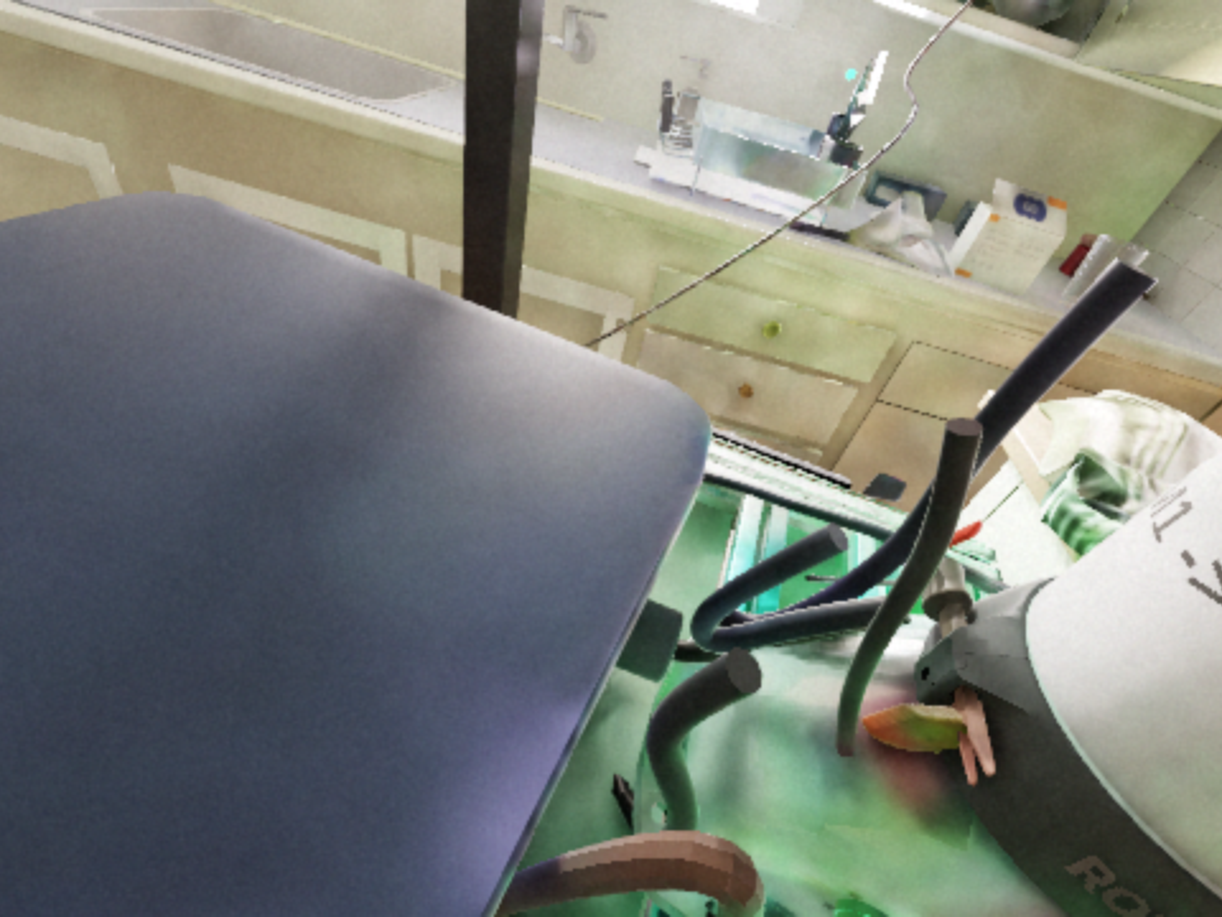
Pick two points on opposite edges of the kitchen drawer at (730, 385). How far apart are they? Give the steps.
Actual size ≈ 44.7 cm
Edge pixels: (639, 360), (842, 416)
Apparent size = √((842 - 639)² + (416 - 360)²) = 211 px
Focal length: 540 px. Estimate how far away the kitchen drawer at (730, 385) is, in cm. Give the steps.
Distance = focal length × actual size / apparent size = 540 × 44.7 / 211 = 114.4 cm
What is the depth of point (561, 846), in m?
0.262
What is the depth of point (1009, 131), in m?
1.223
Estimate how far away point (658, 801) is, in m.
0.239
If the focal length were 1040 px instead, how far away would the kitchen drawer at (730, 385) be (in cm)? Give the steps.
Distance = focal length × actual size / apparent size = 1040 × 44.7 / 211 = 220.3 cm
